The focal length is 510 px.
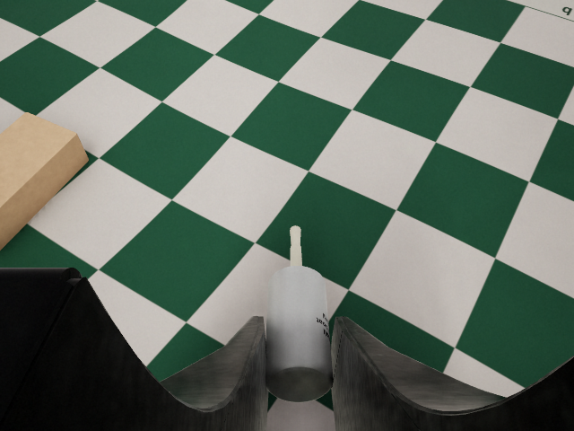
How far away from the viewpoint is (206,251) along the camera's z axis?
0.580 feet

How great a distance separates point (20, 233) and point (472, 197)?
0.534 feet

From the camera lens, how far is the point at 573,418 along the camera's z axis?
2.9 cm

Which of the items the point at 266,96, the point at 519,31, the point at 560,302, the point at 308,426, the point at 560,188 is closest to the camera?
the point at 308,426

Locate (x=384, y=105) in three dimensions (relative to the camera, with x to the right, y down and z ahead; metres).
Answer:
(0.041, -0.047, 0.217)

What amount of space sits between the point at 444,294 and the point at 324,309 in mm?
57

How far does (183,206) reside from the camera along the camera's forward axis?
188mm

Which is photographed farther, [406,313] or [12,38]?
[12,38]

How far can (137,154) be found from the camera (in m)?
0.202

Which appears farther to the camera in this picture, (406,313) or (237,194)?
(237,194)

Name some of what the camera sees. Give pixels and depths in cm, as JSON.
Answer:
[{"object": "white cylinder", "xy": [289, 286], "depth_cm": 13.0}]

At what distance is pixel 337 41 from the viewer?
0.803ft

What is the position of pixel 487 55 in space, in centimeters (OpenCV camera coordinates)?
(9.2, -7.4, 23.6)

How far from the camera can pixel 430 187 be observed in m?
0.192

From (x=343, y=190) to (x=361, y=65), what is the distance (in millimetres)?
74

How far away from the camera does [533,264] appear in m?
0.173

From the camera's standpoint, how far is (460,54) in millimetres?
237

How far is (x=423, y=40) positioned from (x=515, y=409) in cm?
23.4
